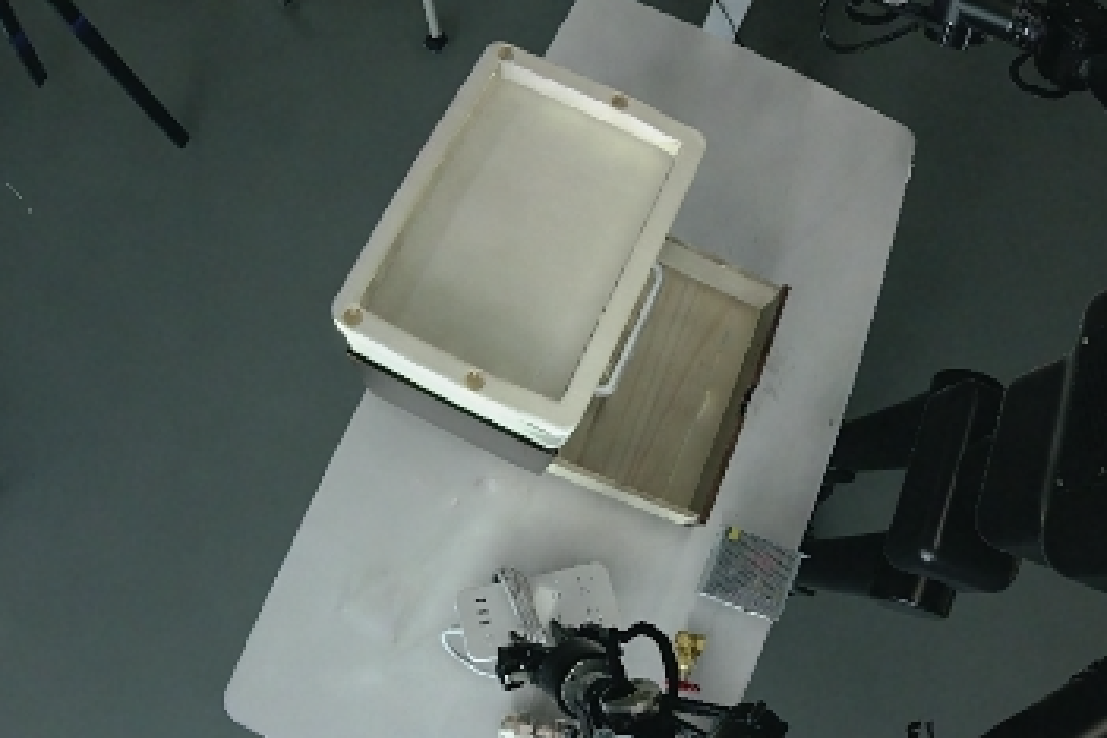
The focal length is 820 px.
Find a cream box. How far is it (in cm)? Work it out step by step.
Pixel: (518, 294)
Endpoints: (403, 179), (636, 296)
Size in pixels = √((636 − 403)² + (296 − 179)²) = 261 px
True size ≈ 25.1 cm
Depth = focal length × true size ÷ size in pixels = 820 × 25.1 ÷ 261 = 78.9 cm
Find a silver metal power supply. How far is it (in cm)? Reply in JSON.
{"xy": [749, 572], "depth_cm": 95.3}
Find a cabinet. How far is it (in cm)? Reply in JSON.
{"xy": [654, 433], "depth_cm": 102.7}
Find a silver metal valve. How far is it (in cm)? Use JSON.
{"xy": [544, 733], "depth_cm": 85.9}
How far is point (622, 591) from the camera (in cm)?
96.7
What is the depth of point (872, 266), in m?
1.173
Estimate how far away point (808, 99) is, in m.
1.261
